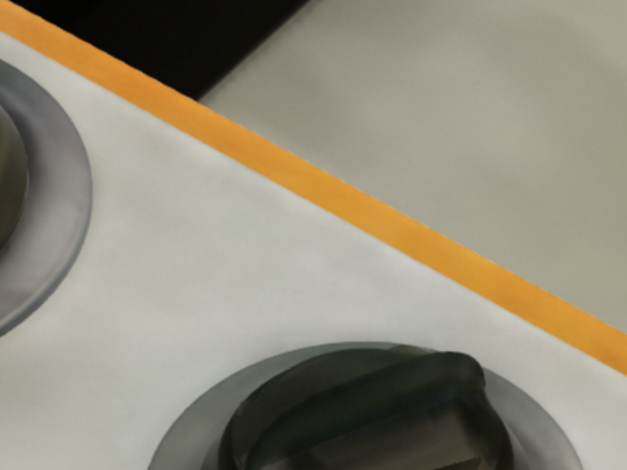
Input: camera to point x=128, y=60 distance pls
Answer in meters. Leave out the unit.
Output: 1.25
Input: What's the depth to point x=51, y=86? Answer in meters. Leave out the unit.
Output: 0.46
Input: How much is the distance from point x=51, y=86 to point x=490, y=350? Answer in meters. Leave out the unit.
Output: 0.07
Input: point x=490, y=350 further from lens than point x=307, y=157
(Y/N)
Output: N
